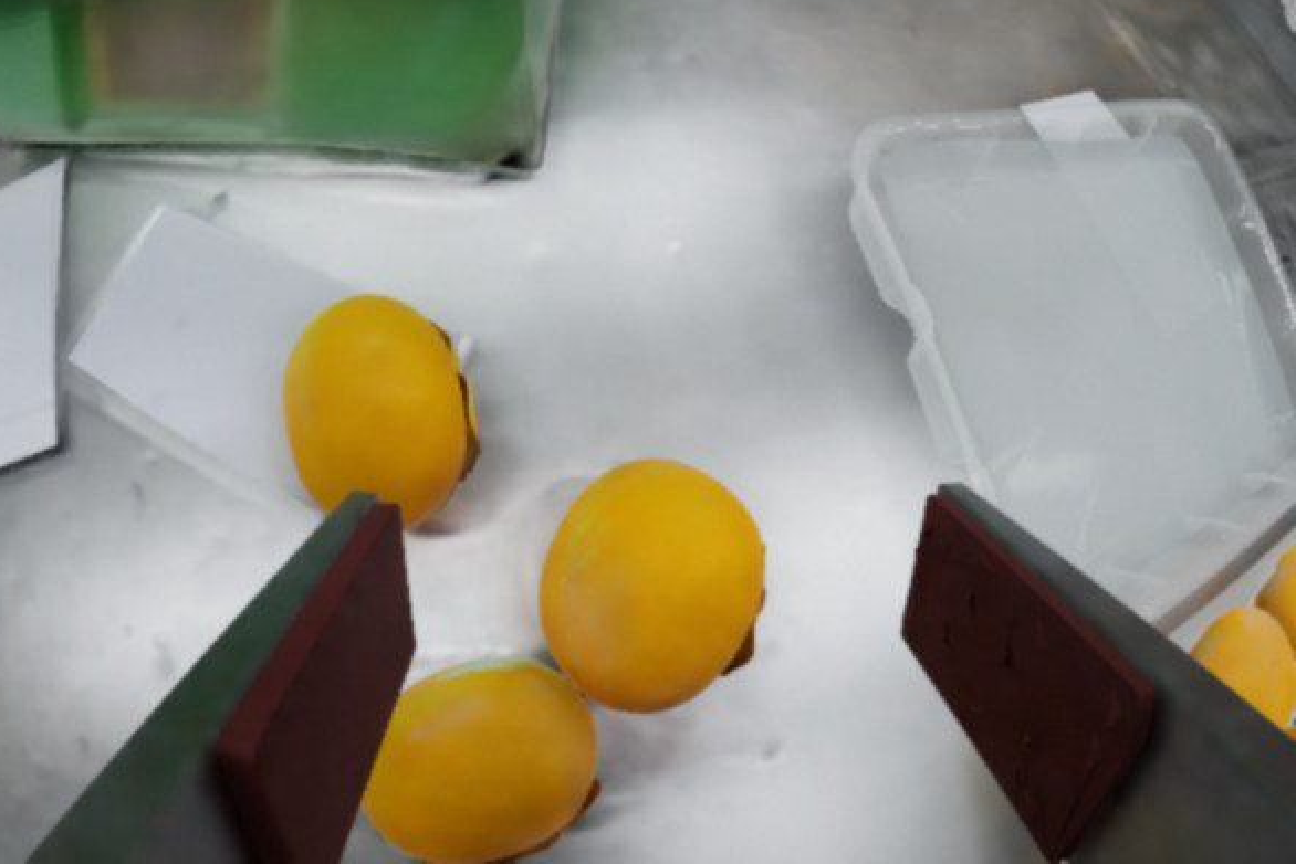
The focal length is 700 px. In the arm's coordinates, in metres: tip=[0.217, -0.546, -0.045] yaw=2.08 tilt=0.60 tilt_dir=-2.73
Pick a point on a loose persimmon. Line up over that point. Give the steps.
Loose persimmon: at (363, 385)
Spot straight below the gripper: (623, 596)
Error right in the image: about -0.051 m
Error up in the image: about 0.040 m
Image right, in the arm's axes = (cos(yaw), sin(yaw)) = (cos(2.08), sin(2.08)) = (-0.487, 0.873)
Image up, in the arm's axes = (-sin(yaw), cos(yaw)) = (-0.873, -0.487)
Move = error right * image right + error up * image up = -0.051 * (-0.487, 0.873) + 0.040 * (-0.873, -0.487) = (-0.010, -0.064) m
New position = tip + move = (0.217, -0.546) + (-0.010, -0.064) = (0.207, -0.610) m
Distance to move = sqrt((-0.010)^2 + (-0.064)^2) = 0.065 m
Lined up already (within 0.02 m)? 0.065 >= 0.02, so no
